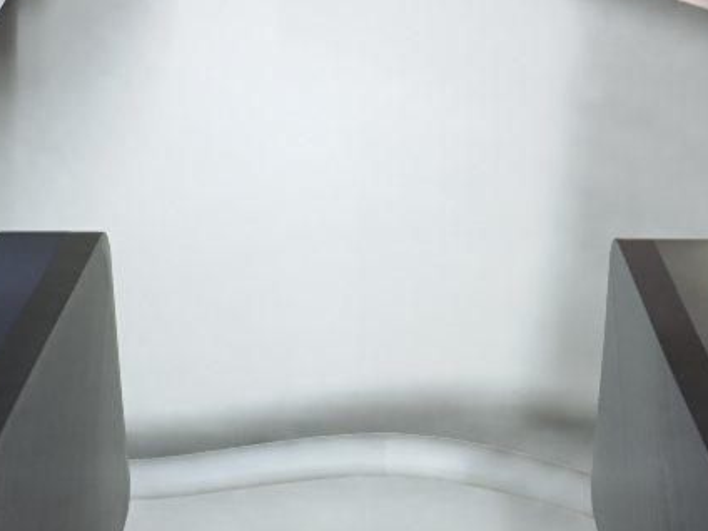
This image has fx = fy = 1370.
What distance separates the spot at (64, 87) from the spot at (271, 359)? Answer in m.
It comes to 0.064m.
What distance separates the spot at (673, 119) from the spot at (164, 466)? Answer in m.
It comes to 0.108m.
What distance separates the spot at (176, 92) from the spot at (121, 55)? Answer in m.
It comes to 0.012m.
Can you tell how far the spot at (164, 466) is from the camera? Answer in m.
Depth: 0.245m.
camera to the spot at (271, 359) distance pls
Answer in m.
0.261m from the camera.
